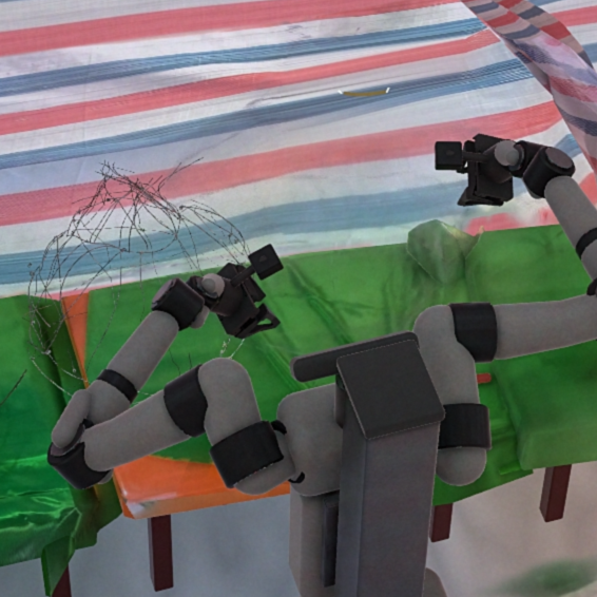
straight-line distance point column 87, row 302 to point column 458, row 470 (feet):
3
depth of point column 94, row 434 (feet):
13
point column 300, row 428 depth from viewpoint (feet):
12
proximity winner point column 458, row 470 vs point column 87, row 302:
point column 458, row 470
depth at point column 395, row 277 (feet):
15
